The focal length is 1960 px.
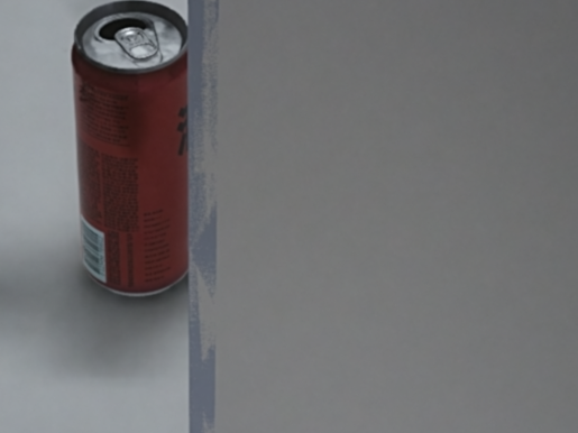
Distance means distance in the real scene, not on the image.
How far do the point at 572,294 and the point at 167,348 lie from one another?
0.271 metres

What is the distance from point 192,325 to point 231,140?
0.096 m

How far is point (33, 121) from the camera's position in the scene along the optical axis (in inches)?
42.74

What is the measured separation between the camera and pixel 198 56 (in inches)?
26.46

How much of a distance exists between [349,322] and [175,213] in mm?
213

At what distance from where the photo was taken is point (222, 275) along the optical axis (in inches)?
29.26

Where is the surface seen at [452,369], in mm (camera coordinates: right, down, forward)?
(65, 61, 779)

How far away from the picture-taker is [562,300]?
0.753 meters

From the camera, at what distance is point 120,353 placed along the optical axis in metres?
0.957

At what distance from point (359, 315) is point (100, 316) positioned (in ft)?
0.817

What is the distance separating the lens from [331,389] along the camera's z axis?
78.7 cm

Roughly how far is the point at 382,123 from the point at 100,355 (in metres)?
0.308

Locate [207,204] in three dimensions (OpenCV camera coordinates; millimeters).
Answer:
(-30, -4, 719)

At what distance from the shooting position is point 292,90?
682mm

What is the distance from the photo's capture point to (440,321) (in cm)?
76.1

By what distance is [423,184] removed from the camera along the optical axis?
71.2cm

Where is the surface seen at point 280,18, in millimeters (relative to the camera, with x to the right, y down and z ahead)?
(-3, -67, 661)
